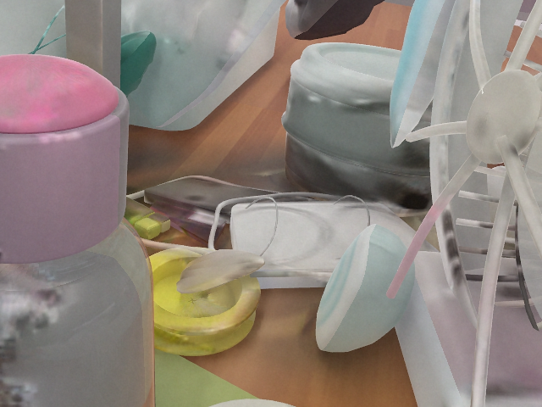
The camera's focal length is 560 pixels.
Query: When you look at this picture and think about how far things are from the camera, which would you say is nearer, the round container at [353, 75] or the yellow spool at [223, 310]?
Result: The yellow spool is in front.
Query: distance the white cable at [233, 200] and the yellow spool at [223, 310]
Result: Approximately 101 millimetres.
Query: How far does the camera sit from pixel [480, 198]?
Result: Close to 277 millimetres.
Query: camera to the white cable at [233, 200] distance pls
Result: 371 millimetres or so.
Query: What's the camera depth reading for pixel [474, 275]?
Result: 265 millimetres from the camera.
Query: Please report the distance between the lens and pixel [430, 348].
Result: I'd estimate 238 millimetres.
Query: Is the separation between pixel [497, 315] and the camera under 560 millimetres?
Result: yes
